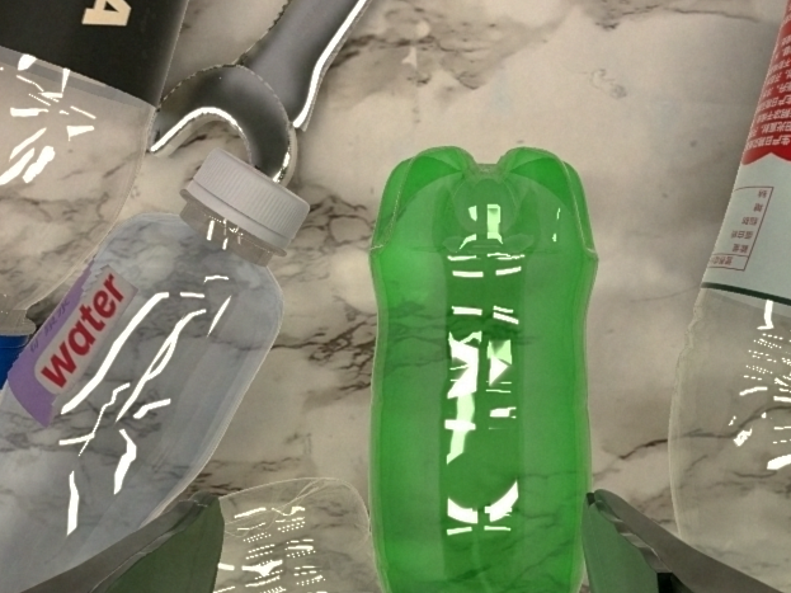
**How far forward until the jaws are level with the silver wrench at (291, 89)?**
Approximately 13.9 cm

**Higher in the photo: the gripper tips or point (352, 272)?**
Point (352, 272)

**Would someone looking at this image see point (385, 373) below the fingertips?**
No

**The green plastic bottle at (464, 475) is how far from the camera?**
Approximately 18.0 cm

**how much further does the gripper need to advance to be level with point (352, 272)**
Approximately 10.7 cm

